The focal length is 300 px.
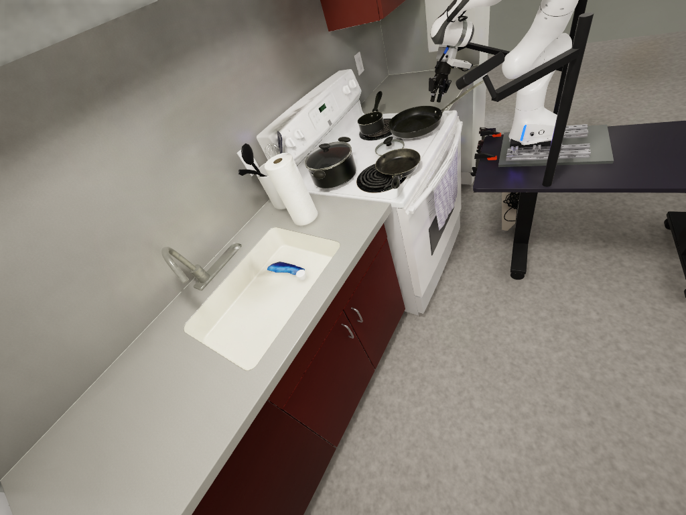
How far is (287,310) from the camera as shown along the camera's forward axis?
116.5cm

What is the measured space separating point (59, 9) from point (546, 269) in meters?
2.35

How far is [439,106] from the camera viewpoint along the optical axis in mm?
1652

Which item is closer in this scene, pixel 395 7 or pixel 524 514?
pixel 524 514

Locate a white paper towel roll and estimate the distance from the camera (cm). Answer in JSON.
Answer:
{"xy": [295, 203], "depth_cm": 120.8}

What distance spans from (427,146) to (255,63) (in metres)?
0.84

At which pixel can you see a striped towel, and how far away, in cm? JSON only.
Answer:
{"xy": [443, 191], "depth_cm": 139.4}

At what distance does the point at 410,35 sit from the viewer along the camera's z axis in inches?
75.84

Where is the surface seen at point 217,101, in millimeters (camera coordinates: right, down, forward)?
(-493, -612, 1191)

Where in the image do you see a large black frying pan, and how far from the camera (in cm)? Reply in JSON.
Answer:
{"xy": [418, 119], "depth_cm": 159.2}

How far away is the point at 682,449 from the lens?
117.3 centimetres

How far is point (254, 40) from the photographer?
1.26 meters

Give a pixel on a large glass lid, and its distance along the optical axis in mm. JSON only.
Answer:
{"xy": [335, 155], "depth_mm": 1335}

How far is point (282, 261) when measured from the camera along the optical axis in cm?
136.0

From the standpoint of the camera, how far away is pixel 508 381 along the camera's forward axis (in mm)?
1494

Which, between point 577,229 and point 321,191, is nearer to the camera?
point 321,191

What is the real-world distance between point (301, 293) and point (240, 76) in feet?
3.04

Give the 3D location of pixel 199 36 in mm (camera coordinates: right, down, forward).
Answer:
(-513, -791, 1087)

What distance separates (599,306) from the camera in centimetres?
160.3

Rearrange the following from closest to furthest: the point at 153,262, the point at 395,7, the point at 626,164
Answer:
the point at 153,262 < the point at 626,164 < the point at 395,7

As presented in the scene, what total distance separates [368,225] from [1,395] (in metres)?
1.23
